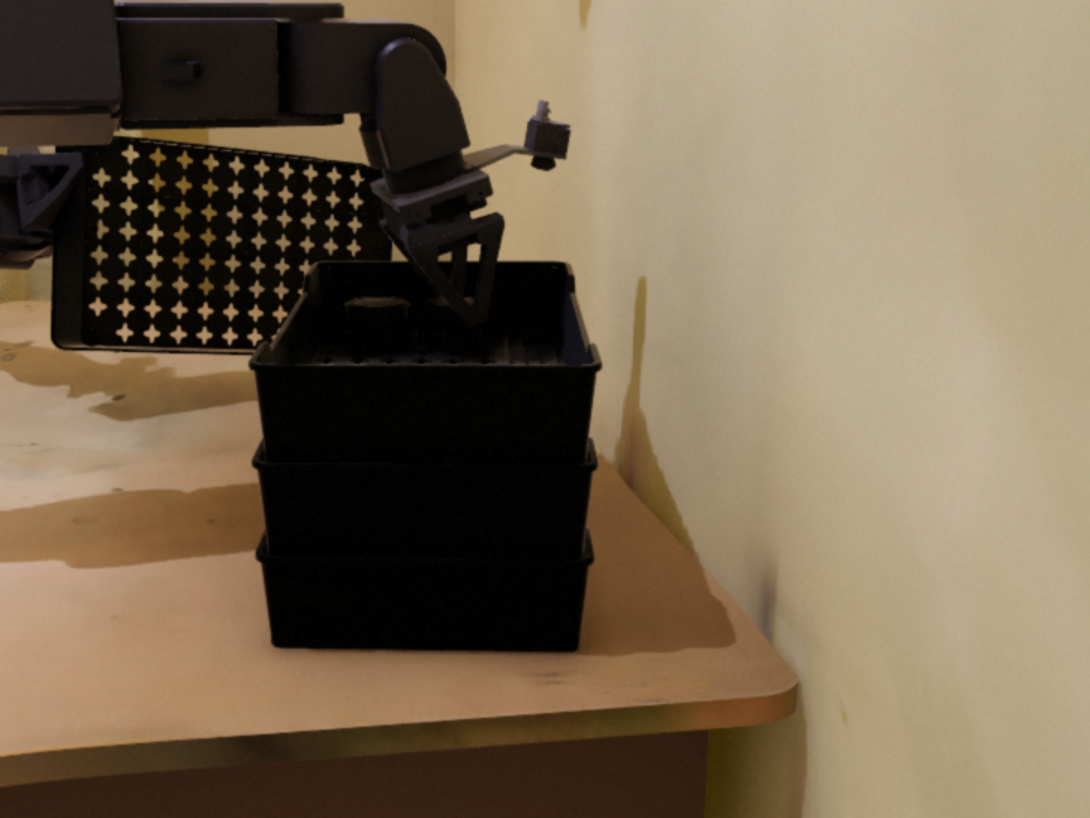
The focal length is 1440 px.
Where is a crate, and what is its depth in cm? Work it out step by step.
Position in the image: (527, 529)
Endpoints: (260, 498), (589, 498)
Apparent span = 589 - 260 = 329 px
Real span: about 18.3 cm
Depth = focal length * real span / apparent span = 1440 * 18.3 / 329 = 80.1 cm
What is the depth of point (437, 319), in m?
1.02
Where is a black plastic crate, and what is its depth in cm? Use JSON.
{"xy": [74, 250], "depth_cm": 125.1}
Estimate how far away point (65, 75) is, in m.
0.85
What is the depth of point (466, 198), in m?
0.97
